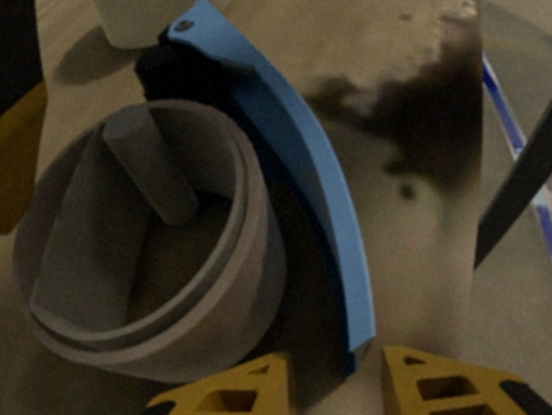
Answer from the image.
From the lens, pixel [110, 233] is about 4.8 inches away.
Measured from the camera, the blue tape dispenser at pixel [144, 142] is 4.3 inches away.
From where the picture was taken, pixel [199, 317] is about 3.1 inches away.
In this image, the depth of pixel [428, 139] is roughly 6.2 inches.
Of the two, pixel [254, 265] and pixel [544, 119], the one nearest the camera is pixel [254, 265].
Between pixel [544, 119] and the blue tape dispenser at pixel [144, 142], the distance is 15.1 inches.
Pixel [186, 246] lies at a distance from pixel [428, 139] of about 4.5 inches.
